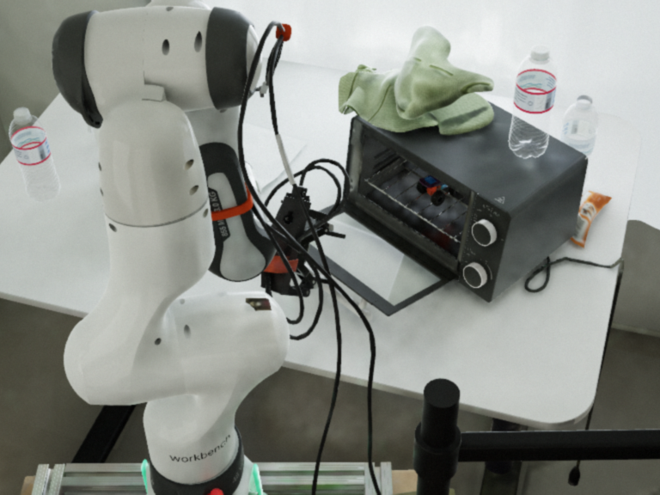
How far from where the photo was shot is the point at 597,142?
2.046 m

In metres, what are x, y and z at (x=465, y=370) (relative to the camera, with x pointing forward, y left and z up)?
(1.657, -0.215, -0.196)

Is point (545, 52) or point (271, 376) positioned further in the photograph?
point (271, 376)

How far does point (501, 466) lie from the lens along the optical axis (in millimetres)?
2326

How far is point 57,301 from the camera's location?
5.873 ft

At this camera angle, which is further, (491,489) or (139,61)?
(491,489)

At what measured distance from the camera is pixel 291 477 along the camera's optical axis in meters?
1.477

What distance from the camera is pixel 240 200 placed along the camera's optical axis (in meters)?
1.306

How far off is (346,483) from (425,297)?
0.414 m

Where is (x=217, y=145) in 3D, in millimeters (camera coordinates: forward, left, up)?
(1248, 134, 122)

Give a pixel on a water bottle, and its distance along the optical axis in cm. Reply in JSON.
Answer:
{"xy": [24, 137], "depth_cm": 185.5}

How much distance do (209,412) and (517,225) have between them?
0.665 m

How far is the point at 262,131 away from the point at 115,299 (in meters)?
1.033

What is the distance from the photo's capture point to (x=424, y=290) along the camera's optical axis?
5.660 feet

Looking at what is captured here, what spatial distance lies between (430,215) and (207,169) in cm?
68.5

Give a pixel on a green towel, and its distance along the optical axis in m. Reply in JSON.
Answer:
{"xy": [419, 85], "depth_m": 1.697}

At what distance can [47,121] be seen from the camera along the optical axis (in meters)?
2.147

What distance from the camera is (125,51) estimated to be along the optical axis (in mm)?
1041

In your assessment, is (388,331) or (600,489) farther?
(600,489)
